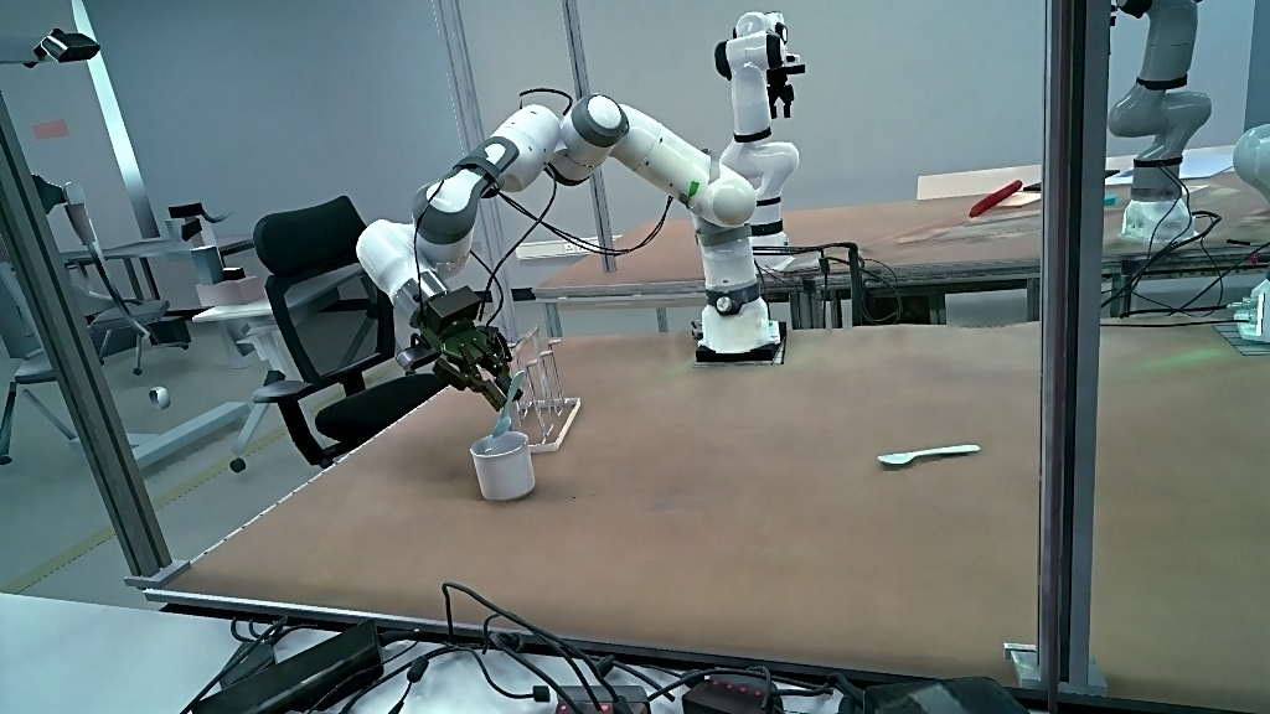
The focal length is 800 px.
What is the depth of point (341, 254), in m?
2.802
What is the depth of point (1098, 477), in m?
1.098
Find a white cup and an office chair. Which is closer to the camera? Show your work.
White cup: at (497, 462), depth ≈ 125.5 cm
Office chair: at (356, 327), depth ≈ 292.9 cm
Compare the depths: 125.5 < 292.9
Answer: white cup
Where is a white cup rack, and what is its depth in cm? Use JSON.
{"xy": [536, 337], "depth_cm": 162.4}
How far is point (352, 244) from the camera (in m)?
2.824
